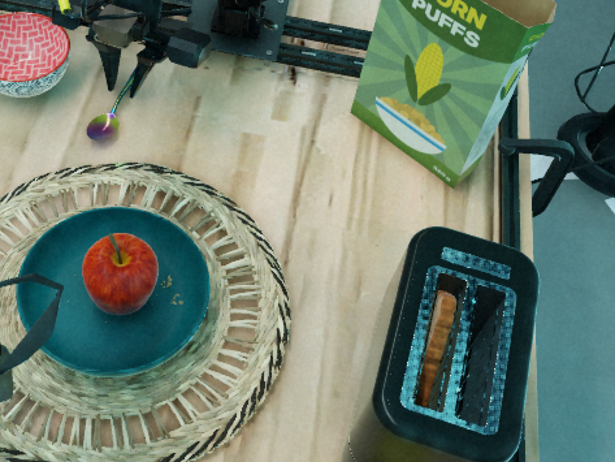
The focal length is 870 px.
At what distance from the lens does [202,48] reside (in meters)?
1.00

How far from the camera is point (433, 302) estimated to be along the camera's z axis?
2.684 feet

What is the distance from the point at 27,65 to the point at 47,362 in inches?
16.34

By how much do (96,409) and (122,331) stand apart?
0.278 feet

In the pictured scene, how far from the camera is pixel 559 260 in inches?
80.48

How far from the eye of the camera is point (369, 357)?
2.795 feet

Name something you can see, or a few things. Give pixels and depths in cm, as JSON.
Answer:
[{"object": "red apple", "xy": [107, 272], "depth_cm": 83.5}, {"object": "cereal box", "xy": [442, 91], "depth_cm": 98.5}, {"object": "black toaster", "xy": [446, 460], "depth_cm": 73.2}, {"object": "round woven placemat", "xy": [59, 460], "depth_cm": 81.3}, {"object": "bread slice", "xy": [446, 302], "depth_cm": 76.6}]

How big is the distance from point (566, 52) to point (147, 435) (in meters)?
1.96

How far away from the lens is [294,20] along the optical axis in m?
1.18

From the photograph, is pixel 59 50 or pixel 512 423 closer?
pixel 512 423

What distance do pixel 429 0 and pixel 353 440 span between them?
0.45m

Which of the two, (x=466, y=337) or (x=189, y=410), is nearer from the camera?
(x=466, y=337)

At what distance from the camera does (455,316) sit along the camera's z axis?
0.79 meters

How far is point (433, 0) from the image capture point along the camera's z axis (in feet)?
2.99

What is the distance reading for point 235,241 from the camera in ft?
3.22

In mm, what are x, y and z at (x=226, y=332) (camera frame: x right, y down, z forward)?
(-85, 106, 917)

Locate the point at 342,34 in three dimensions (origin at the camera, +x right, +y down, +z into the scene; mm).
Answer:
(48, -266, 1175)

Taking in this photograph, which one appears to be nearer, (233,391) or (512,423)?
(512,423)
